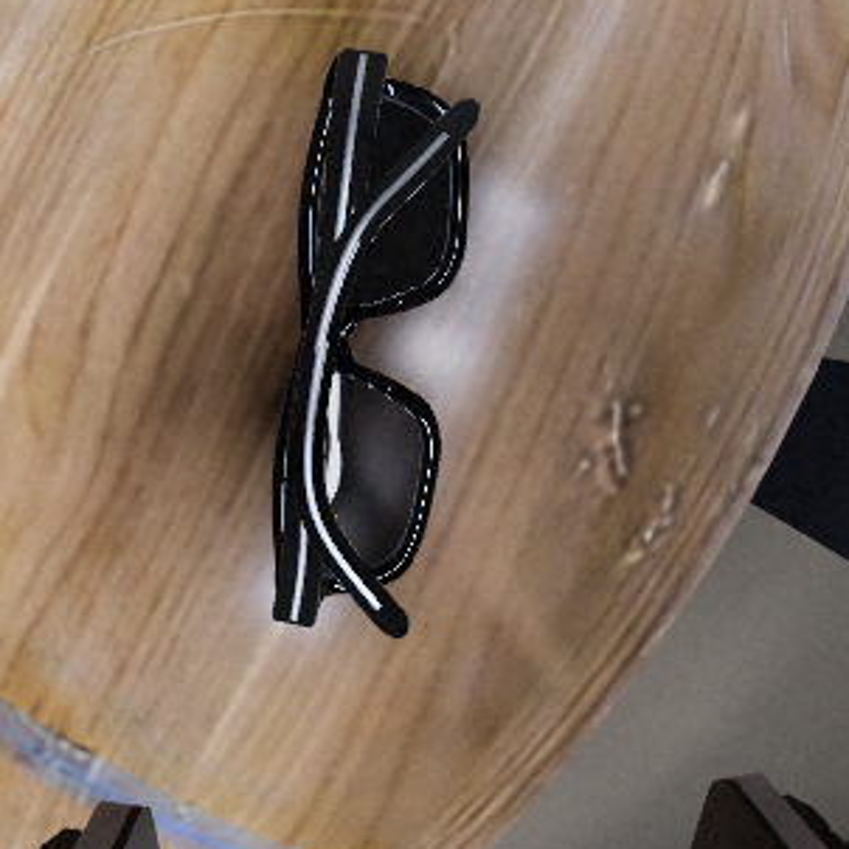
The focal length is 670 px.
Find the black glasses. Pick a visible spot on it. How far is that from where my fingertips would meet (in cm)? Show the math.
Where the fingertips would meet: pixel (436, 832), depth ~ 8.5 cm
Black glasses: pixel (355, 479), depth ~ 17.8 cm
Ahead = object depth - fingertip depth = 17.8 - 8.5 = 9.3 cm
Right of the fingertips ~ -1.3 cm
Down from the fingertips ~ -4.2 cm
Straight-line distance = sqrt(ahead**2 + right**2 + down**2) = sqrt(9.3**2 + (-1.3)**2 + (-4.2)**2) = 10.3 cm
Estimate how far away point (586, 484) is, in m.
0.18
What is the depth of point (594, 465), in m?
0.18
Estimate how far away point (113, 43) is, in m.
0.17
